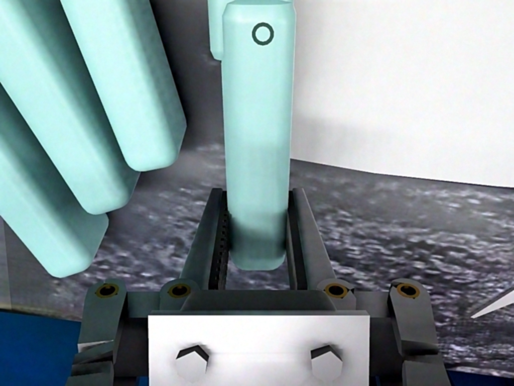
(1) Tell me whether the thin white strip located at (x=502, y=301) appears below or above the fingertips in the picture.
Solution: below
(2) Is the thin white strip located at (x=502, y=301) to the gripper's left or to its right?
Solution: right
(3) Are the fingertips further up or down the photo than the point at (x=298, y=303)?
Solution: up
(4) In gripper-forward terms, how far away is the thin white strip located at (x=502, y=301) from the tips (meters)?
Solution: about 0.049m
